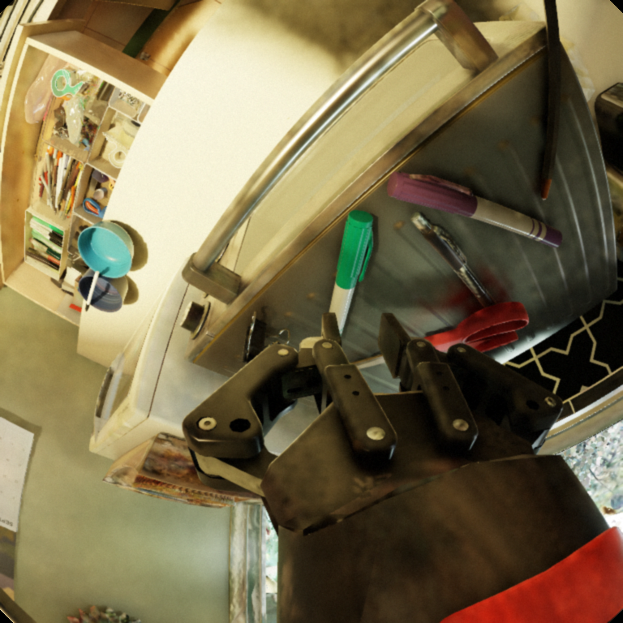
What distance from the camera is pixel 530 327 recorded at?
0.263 metres

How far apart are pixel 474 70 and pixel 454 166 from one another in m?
0.060

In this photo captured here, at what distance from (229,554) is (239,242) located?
99.9 centimetres

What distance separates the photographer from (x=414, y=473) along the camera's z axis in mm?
65

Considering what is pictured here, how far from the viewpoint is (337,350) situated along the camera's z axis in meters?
0.120

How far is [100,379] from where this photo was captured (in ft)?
2.559

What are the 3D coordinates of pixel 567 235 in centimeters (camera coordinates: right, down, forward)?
(20.7, -6.1, 17.2)

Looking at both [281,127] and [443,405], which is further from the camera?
[281,127]

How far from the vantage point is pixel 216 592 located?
2.025 ft

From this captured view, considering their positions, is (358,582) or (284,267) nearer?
(358,582)

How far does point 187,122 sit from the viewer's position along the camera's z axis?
323 millimetres

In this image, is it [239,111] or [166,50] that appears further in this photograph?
[166,50]

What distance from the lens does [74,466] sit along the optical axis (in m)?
0.578

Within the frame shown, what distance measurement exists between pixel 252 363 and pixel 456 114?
0.160 m

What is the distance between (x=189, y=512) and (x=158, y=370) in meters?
0.726

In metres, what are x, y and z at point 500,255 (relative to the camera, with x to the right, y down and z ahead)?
(0.144, -0.042, 0.192)

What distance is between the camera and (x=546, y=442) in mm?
361
